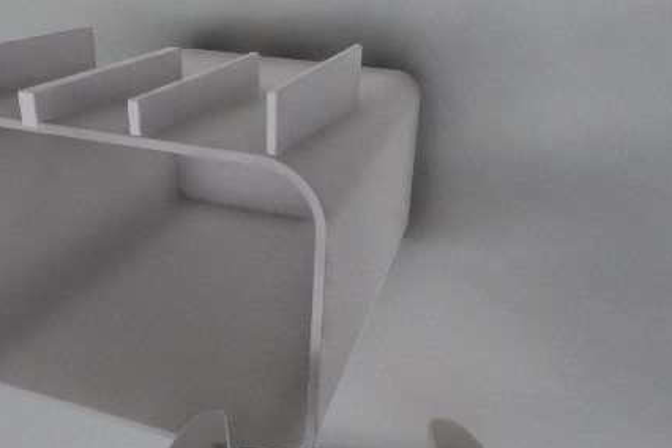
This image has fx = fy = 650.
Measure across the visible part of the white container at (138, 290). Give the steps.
True size ≈ 8.1 cm
Edge pixels: (129, 427), (155, 52)
Apparent size = √((155 − 129)² + (427 − 52)²) = 376 px
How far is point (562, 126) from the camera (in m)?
0.182
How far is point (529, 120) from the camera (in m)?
0.185
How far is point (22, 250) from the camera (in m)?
0.165
